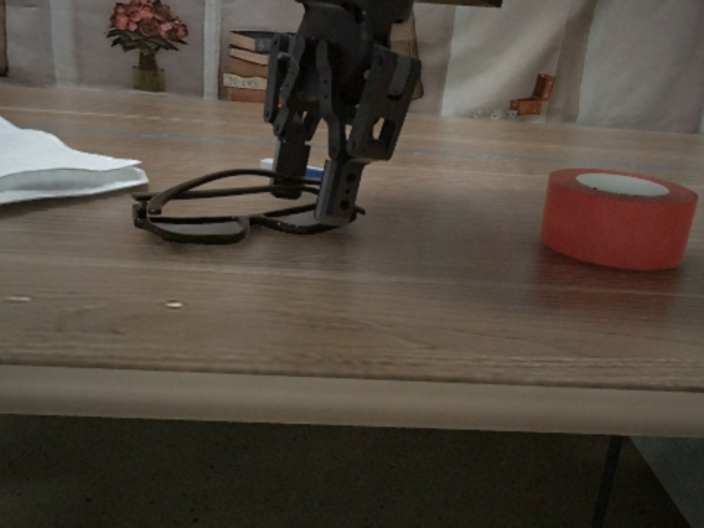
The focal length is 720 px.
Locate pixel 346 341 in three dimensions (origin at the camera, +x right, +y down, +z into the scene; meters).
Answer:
(-0.002, 0.033, 0.307)

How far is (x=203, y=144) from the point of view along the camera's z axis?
2.218 feet

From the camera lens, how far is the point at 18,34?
35.78 inches

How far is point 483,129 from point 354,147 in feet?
1.747

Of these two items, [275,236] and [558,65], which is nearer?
[275,236]

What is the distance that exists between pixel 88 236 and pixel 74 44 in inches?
23.98

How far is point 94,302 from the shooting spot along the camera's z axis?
32.6 cm

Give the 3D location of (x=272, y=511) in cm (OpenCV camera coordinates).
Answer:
(-16.4, 50.8, 147.3)

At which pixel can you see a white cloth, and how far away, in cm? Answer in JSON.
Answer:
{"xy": [21, 166], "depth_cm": 49.0}

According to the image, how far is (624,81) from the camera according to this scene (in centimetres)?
98.7

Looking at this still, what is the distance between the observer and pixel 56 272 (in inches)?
14.05

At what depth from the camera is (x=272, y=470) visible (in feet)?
5.252

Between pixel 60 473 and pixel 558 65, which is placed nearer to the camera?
pixel 558 65

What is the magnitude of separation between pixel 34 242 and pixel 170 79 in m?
0.601

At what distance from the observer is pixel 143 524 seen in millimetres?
1414

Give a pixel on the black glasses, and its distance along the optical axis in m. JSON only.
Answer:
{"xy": [179, 229], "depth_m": 0.417}

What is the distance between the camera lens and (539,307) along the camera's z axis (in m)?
0.358

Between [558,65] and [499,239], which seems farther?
[558,65]

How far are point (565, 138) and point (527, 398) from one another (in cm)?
64.8
